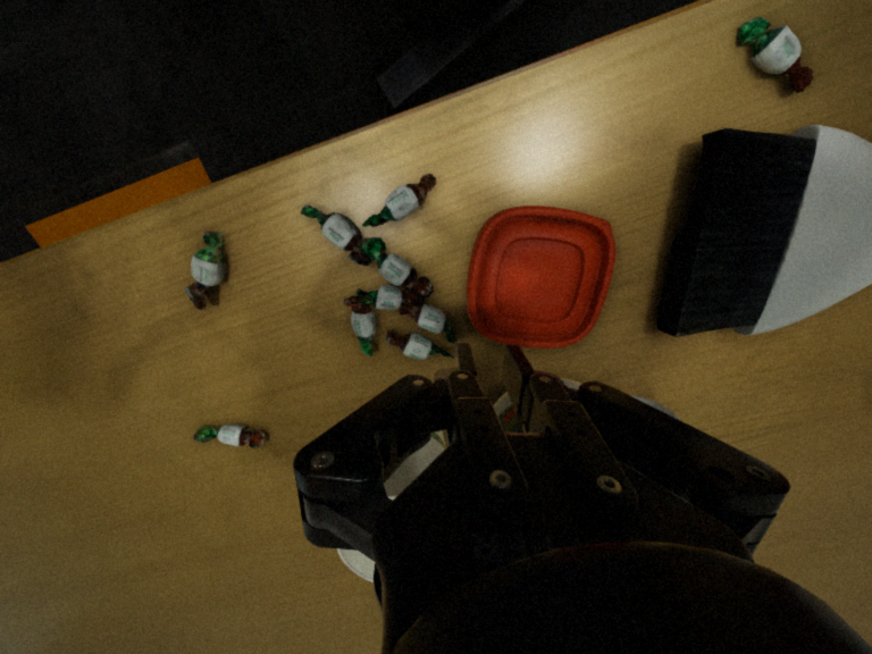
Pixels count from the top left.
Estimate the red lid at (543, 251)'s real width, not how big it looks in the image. 11.3 cm
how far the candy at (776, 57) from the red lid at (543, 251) 17.8 cm
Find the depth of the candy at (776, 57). 19.1 cm
